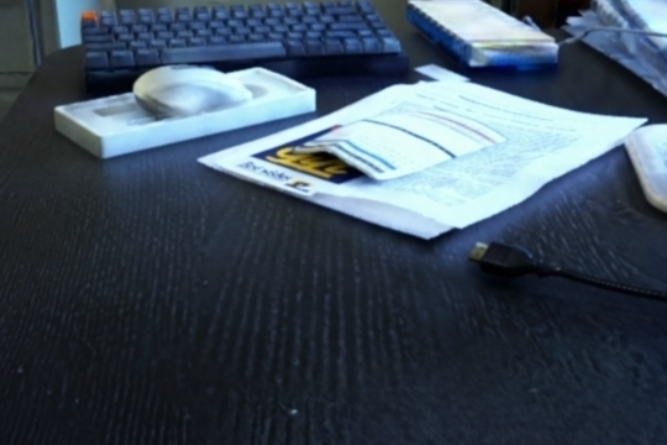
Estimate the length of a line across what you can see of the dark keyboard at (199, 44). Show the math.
True size ~ 30.1 cm
Edges: (81, 52), (392, 33)
Size in the image = sqrt((392 - 81)**2 + (52 - 33)**2) = 312 px
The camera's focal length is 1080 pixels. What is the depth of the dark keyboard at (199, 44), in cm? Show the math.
Depth = focal length * true size / size in the image = 1080 * 30.1 / 312 = 104.2 cm
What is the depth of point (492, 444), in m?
0.486
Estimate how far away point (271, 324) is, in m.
0.593
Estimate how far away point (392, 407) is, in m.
0.515
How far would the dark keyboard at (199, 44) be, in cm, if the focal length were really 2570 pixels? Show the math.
Depth = focal length * true size / size in the image = 2570 * 30.1 / 312 = 247.9 cm
